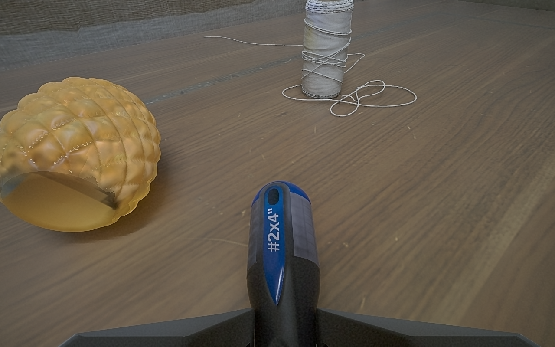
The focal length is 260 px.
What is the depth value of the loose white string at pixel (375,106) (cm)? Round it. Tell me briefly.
Roughly 31cm.

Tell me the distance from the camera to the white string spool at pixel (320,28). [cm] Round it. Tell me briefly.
Somewhere near 27cm.

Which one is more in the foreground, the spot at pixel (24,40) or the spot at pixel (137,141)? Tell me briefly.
The spot at pixel (137,141), by the look of it.

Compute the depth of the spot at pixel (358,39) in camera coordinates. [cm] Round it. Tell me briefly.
The depth is 52cm.

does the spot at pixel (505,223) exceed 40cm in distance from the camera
No

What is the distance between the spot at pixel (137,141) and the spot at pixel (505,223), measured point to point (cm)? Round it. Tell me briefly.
Somewhere around 25cm.

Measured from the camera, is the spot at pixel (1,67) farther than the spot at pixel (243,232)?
Yes

